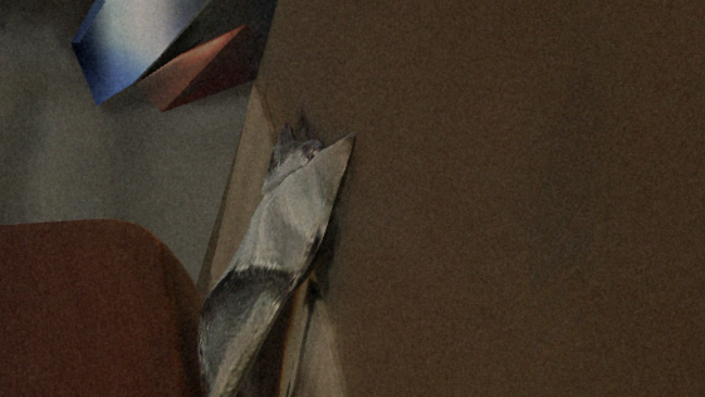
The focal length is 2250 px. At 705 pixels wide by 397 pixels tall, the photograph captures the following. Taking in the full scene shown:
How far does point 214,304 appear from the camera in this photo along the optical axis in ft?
1.382

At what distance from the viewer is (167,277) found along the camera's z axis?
435 mm

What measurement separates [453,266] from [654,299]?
0.261ft

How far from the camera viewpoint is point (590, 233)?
0.892ft

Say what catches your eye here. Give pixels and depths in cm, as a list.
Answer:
- crumpled silver tape (265, 263): 41.1 cm

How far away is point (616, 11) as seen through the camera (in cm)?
27.3

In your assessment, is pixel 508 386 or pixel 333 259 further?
pixel 333 259

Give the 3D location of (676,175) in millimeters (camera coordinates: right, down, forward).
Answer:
(36, -3, 247)

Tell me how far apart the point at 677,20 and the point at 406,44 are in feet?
0.394

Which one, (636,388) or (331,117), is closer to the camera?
(636,388)

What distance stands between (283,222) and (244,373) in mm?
30

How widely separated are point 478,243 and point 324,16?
0.408 feet

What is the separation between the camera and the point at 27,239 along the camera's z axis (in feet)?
1.458

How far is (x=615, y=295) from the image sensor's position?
261 mm

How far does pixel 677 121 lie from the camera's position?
24.9 centimetres

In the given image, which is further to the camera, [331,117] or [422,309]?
[331,117]

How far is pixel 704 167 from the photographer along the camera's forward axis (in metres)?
0.240

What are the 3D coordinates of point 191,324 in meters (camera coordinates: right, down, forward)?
(-0.031, 0.024, 0.430)
